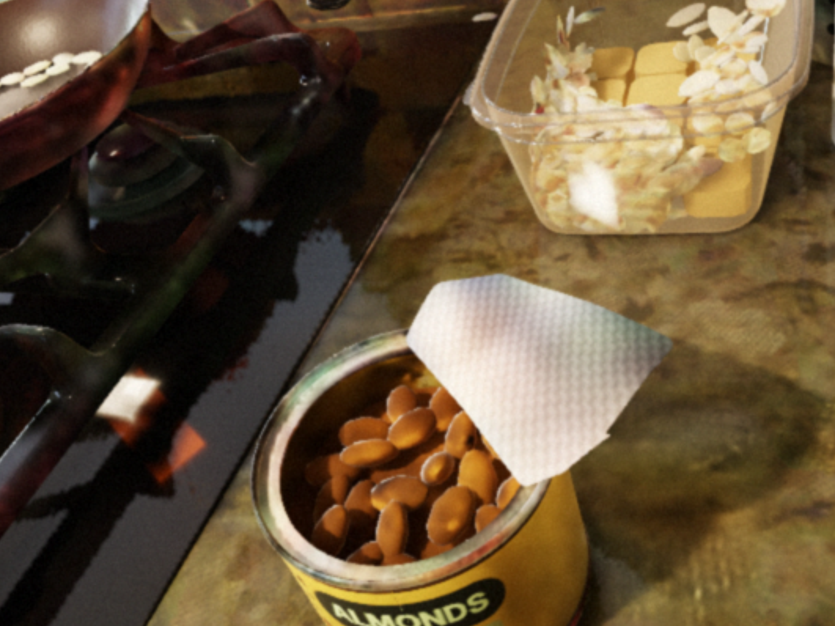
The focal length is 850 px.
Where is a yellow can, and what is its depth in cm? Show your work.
Location: (502, 337)
Edge pixels: (267, 422), (586, 531)
Span in the image = sqrt((586 - 267)**2 + (531 - 422)**2) = 337 px
True span ~ 9.4 cm
Depth = focal length * true span / span in the image = 850 * 9.4 / 337 = 23.7 cm
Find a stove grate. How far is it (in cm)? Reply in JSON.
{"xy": [220, 47], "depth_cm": 56.3}
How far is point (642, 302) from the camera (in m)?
0.33
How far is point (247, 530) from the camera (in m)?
0.29
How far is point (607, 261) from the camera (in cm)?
35.0
